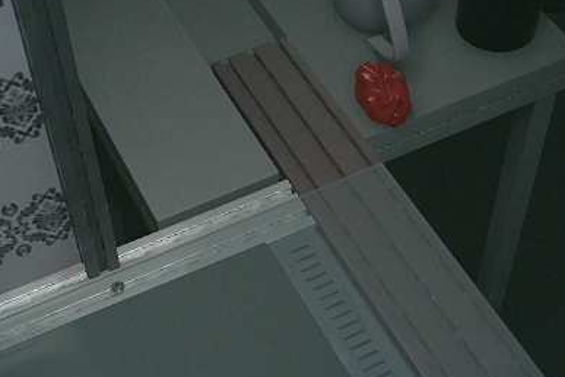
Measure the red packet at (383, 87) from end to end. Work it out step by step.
True size ≈ 6.1 cm
Endpoints: (383, 62), (383, 123)
Size in the image = 123 - 62 = 61 px
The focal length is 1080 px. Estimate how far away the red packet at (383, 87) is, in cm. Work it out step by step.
Depth = focal length · true size / size in the image = 1080 · 6.1 / 61 = 108.0 cm
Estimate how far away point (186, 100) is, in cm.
110.4
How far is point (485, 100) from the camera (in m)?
1.12
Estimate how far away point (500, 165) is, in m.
2.05
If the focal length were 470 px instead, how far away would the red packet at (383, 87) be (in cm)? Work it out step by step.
Depth = focal length · true size / size in the image = 470 · 6.1 / 61 = 47.0 cm
